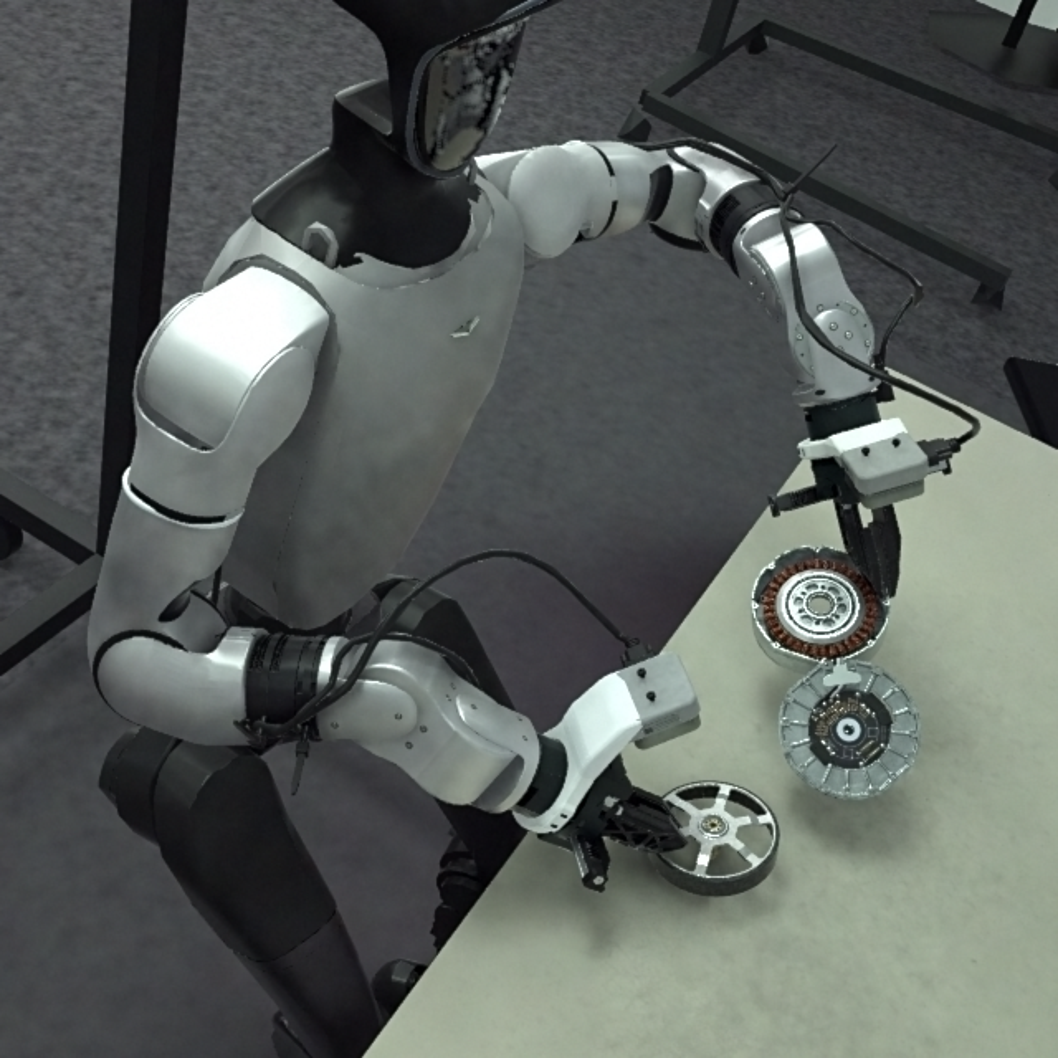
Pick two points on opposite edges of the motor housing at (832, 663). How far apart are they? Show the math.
Real size ≈ 18.9 cm
Endpoints: (802, 545), (867, 798)
Size in pixels = √((867 − 802)² + (798 − 545)²) = 261 px
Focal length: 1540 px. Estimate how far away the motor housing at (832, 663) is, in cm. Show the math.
Depth = focal length × real size ÷ size in pixels = 1540 × 18.9 ÷ 261 = 111.5 cm
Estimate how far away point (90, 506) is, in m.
2.272
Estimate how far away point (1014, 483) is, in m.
1.427
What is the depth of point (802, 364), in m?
1.036
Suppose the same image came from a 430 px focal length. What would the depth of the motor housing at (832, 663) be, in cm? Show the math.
Depth = focal length × real size ÷ size in pixels = 430 × 18.9 ÷ 261 = 31.1 cm
